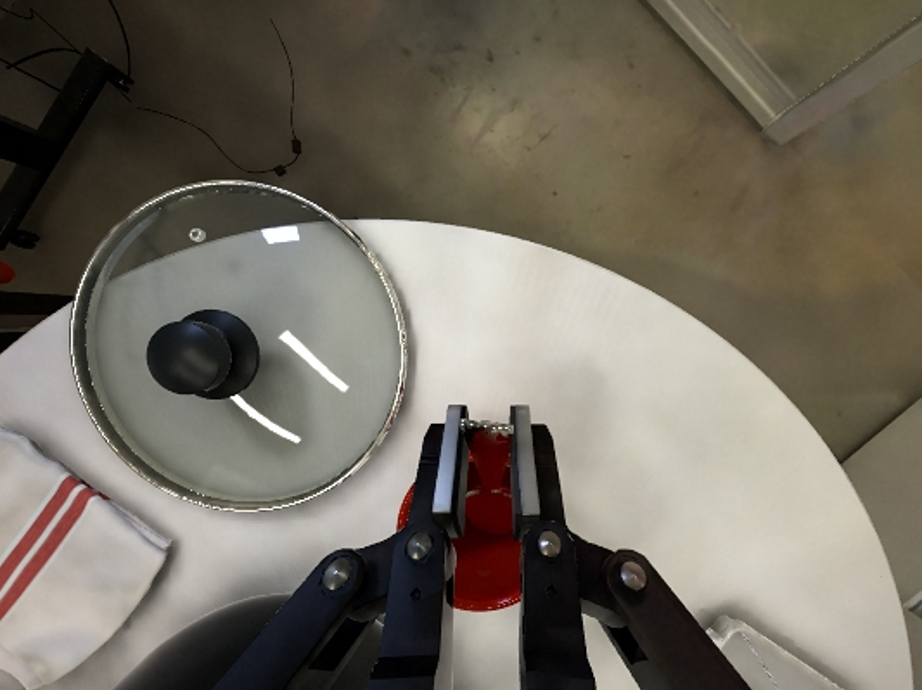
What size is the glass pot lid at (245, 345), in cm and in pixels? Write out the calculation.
True size ~ 24.5 cm
Endpoints: (69, 345), (406, 345)
Size in pixels = 406 - 69 = 337 px
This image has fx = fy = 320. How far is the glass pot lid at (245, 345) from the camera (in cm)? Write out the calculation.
Distance from the camera = focal length * true size / size in pixels = 320 * 24.5 / 337 = 23.3 cm
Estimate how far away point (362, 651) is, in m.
0.221
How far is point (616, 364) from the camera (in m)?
0.253
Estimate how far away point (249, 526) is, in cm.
26.1
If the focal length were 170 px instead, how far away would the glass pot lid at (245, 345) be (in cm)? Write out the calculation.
Distance from the camera = focal length * true size / size in pixels = 170 * 24.5 / 337 = 12.4 cm
